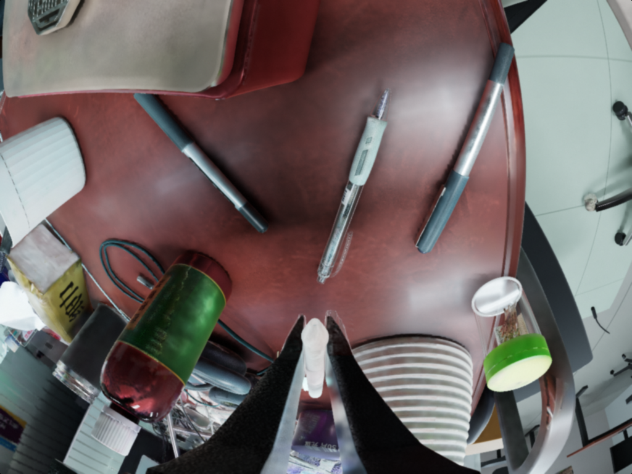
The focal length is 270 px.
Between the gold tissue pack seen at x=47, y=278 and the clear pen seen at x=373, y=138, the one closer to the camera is the clear pen.
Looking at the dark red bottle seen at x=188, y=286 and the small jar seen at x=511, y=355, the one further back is the dark red bottle.
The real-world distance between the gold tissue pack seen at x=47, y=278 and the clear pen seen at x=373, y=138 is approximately 404 mm.
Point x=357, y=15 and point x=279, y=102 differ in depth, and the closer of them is point x=357, y=15.
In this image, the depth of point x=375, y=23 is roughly 105 mm.
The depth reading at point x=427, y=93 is 121 mm.
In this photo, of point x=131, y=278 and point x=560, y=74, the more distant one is point x=560, y=74.
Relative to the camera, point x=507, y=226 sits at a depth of 155 mm.
